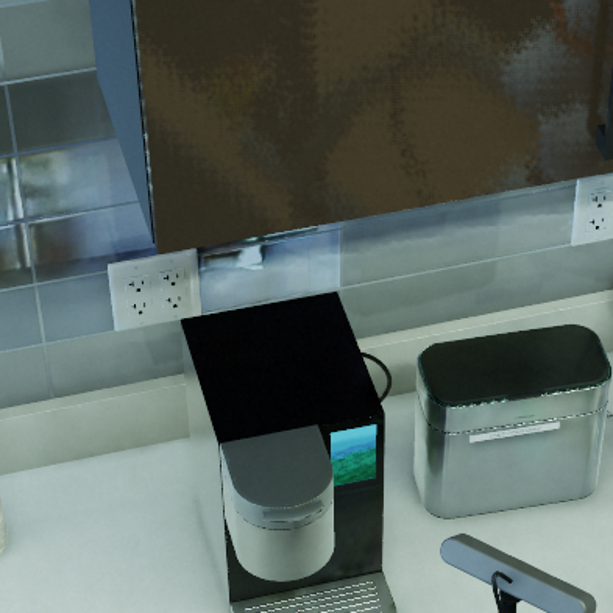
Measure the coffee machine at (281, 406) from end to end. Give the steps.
Real size ≈ 36.3 cm
Opposite edges: (263, 304), (313, 586)
Apparent size = √((313 − 263)² + (586 − 304)²) = 286 px
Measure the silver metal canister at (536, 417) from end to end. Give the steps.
Real size ≈ 25.4 cm
Opposite edges: (414, 435), (606, 407)
Apparent size = √((606 − 414)² + (435 − 407)²) = 194 px
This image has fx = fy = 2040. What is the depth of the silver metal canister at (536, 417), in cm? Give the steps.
Distance from the camera = focal length × real size ÷ apparent size = 2040 × 25.4 ÷ 194 = 267.1 cm
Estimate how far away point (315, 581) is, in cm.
259.8
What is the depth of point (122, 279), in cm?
262.0
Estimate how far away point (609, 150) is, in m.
2.225
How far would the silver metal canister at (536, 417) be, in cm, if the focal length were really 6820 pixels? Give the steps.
Distance from the camera = focal length × real size ÷ apparent size = 6820 × 25.4 ÷ 194 = 892.9 cm
